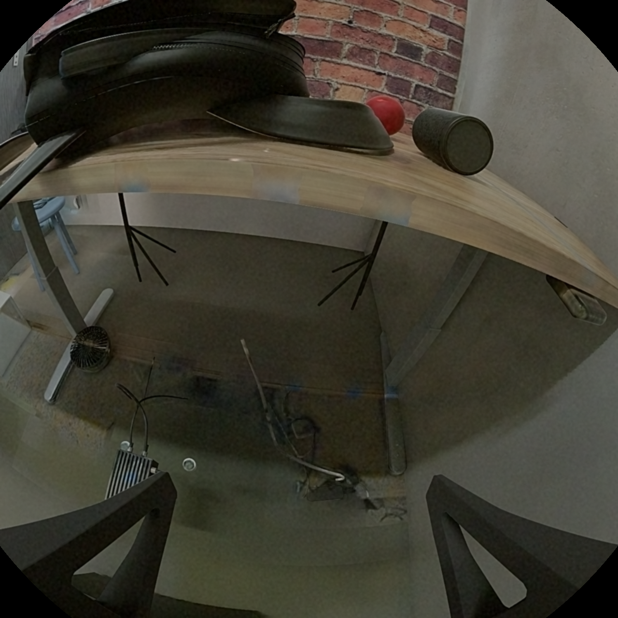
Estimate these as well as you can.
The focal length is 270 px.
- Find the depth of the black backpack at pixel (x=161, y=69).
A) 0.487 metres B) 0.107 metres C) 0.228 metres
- B) 0.107 metres
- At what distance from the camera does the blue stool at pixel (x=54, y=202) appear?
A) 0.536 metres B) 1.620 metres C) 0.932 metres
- C) 0.932 metres
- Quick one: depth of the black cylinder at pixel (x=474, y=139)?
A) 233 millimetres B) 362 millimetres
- A) 233 millimetres
